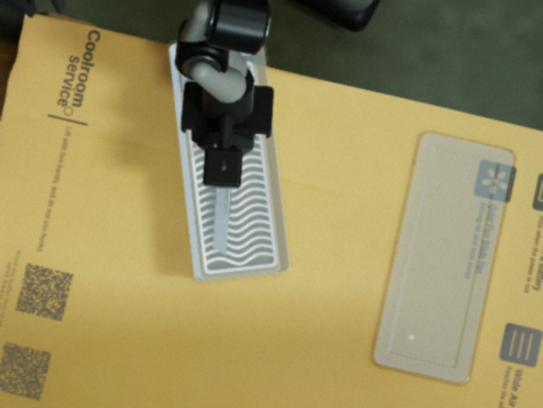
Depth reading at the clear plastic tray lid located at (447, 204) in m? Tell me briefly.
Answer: Roughly 2.13 m.
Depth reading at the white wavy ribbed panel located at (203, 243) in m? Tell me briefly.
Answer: Roughly 2.10 m.
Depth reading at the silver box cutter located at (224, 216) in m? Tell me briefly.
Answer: Roughly 2.09 m.
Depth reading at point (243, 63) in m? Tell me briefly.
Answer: Roughly 1.97 m.
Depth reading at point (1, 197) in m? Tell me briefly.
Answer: Roughly 2.11 m.
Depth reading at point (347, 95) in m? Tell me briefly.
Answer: Roughly 2.14 m.
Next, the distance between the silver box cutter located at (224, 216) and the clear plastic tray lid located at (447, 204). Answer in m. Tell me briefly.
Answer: Around 0.27 m, point to point.
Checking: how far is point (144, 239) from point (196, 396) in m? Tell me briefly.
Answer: Approximately 0.19 m.
